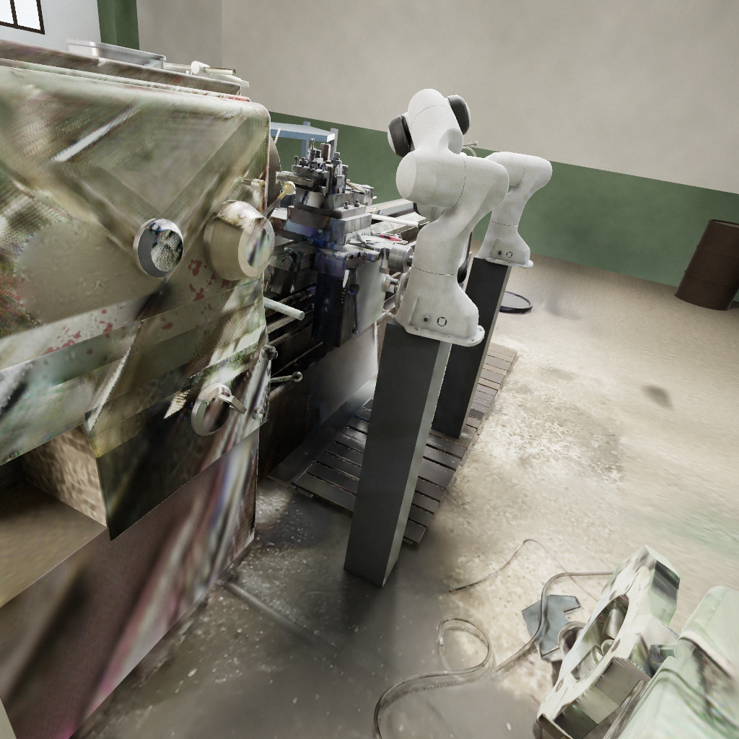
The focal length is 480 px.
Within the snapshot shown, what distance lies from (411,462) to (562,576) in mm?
840

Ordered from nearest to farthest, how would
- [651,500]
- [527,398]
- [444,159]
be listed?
[444,159], [651,500], [527,398]

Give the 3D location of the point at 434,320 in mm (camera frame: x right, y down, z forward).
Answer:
(153, -114, 1120)

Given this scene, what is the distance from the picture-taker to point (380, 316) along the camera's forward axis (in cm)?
222.8

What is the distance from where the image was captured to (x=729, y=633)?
0.912 metres

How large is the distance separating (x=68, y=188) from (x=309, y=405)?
142.8 cm

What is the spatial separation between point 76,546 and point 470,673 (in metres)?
1.074

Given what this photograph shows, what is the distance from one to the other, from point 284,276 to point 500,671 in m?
1.430

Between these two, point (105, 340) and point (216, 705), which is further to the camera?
point (216, 705)

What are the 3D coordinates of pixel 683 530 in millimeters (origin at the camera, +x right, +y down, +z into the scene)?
(1312, 673, 1993)

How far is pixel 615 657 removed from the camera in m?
0.990

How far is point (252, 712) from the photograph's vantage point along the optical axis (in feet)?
3.860

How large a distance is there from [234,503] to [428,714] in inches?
30.19

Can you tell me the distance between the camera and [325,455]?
2034mm

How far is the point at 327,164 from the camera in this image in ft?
5.414

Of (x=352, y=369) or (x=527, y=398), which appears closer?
(x=352, y=369)

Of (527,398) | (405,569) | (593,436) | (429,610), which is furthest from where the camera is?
(527,398)

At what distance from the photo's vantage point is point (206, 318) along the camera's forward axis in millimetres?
1102

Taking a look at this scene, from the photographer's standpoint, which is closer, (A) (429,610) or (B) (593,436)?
(A) (429,610)

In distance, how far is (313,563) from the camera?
5.193 ft

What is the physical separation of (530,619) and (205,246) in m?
1.441

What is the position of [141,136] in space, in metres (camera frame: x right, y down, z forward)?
(-0.389, -0.398, 0.817)

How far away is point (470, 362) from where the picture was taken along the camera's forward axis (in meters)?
2.089
